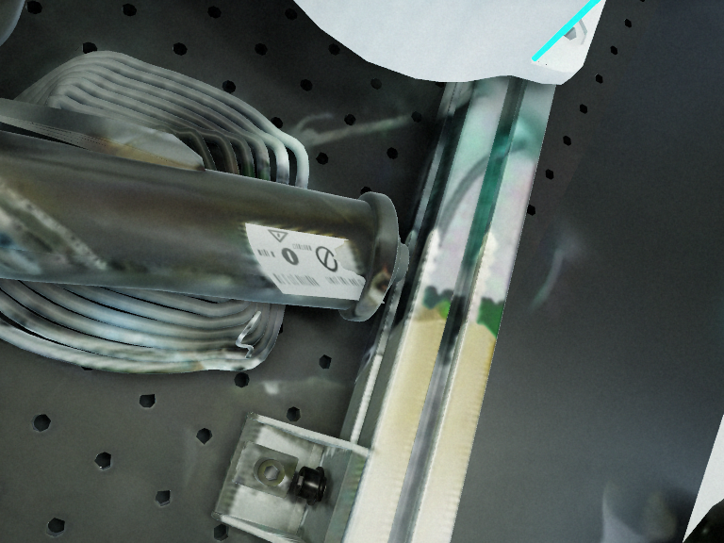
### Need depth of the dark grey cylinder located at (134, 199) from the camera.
Somewhere near 18.8 centimetres.

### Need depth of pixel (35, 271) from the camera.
Somewhere near 18.7 centimetres.

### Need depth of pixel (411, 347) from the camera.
Somewhere near 22.6 centimetres.

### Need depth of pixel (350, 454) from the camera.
Somewhere near 21.2 centimetres.

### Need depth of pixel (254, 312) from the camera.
Somewhere near 23.3 centimetres.

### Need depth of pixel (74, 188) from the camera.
Somewhere near 18.2 centimetres.

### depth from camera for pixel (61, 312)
It's about 21.1 centimetres away.

